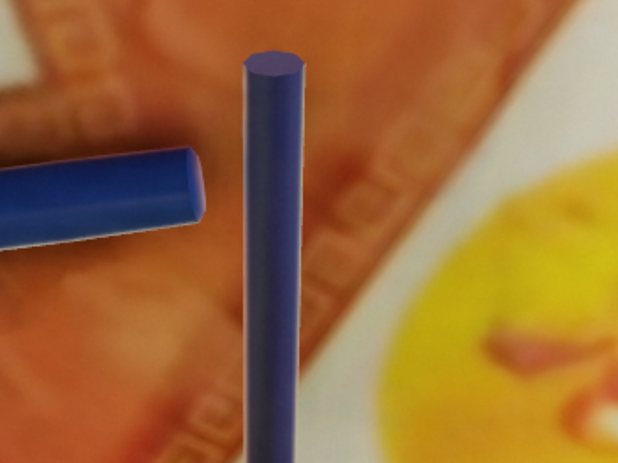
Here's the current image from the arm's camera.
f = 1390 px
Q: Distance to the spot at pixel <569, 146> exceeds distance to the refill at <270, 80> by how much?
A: The spot at pixel <569, 146> is 4.9 cm farther back.
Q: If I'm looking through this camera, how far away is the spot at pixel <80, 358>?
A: Looks like 13.0 cm.
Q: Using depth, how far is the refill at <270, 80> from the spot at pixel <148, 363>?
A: Somewhere around 6.6 cm.
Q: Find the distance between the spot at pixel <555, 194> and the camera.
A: The spot at pixel <555, 194> sits about 12.1 cm away.
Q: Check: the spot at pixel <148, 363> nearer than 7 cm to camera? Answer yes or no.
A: no
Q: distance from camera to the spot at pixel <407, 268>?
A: About 12.5 cm from the camera.
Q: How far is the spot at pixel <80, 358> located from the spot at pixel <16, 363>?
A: My estimate is 0.6 cm.
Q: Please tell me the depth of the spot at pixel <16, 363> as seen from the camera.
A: It's roughly 13.1 cm from the lens.
